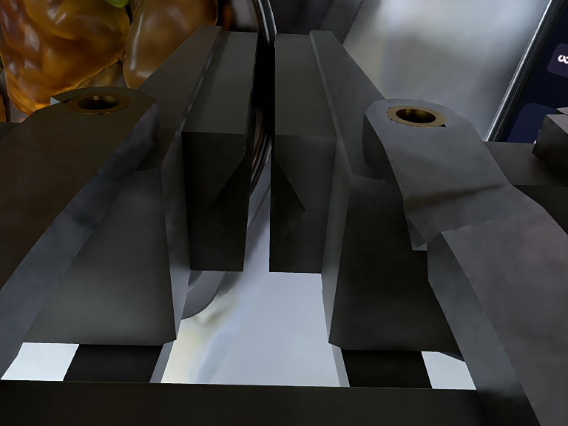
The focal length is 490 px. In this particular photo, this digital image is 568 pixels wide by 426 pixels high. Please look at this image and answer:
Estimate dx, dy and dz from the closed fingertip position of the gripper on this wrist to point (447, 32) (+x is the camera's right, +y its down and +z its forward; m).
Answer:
(0.058, -0.031, 0.052)

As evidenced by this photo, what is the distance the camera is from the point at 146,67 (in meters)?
0.105

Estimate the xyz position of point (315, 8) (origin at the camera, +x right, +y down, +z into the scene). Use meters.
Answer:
(0.010, -0.066, 0.157)

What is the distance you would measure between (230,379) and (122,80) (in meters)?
0.154

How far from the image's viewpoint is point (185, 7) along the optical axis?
0.103 m

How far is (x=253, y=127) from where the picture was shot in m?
0.106

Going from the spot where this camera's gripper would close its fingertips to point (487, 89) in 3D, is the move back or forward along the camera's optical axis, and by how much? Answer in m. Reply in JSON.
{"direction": "forward", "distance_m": 0.055}

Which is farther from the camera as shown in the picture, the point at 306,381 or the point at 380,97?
the point at 306,381

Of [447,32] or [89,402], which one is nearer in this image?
[89,402]

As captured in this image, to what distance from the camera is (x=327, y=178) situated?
0.202ft

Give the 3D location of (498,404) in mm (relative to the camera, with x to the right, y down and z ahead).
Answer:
(10, 9, 23)

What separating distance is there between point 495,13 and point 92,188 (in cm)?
15.8

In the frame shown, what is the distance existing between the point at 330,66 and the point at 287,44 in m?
0.019

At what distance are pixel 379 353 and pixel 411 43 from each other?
13.2 centimetres

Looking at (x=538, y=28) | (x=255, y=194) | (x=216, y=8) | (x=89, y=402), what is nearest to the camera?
(x=89, y=402)

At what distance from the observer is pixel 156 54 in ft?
0.345

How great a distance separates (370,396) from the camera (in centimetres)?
2.6

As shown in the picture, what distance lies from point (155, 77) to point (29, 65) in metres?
0.065

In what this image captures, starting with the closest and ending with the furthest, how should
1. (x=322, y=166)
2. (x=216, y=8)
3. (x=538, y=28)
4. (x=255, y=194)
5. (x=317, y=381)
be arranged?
(x=322, y=166), (x=216, y=8), (x=538, y=28), (x=255, y=194), (x=317, y=381)

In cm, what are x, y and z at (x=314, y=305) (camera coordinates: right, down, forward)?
(1.3, 3.9, 20.4)

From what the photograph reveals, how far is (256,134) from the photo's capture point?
0.401 feet

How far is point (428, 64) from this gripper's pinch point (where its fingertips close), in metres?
0.081

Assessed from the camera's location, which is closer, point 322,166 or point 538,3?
point 322,166

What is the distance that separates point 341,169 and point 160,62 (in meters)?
0.066

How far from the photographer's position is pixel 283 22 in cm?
16.9

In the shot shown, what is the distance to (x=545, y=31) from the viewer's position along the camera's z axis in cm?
14.4

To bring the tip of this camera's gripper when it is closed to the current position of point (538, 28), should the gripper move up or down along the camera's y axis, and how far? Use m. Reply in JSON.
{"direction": "up", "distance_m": 0.027}
